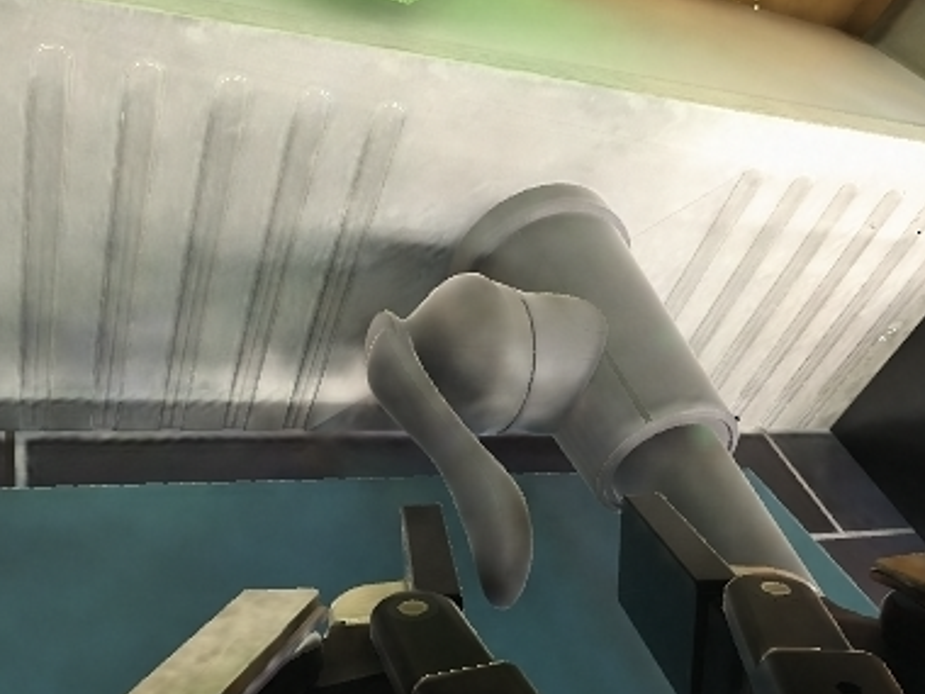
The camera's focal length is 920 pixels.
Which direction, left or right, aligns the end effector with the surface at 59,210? left
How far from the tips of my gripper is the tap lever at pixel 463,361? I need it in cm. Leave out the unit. 4.2
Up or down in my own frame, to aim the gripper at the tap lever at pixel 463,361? up
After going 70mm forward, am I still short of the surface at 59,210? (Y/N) N
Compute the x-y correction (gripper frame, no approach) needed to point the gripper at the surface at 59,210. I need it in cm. 9.7 to the left, then 5.6 up
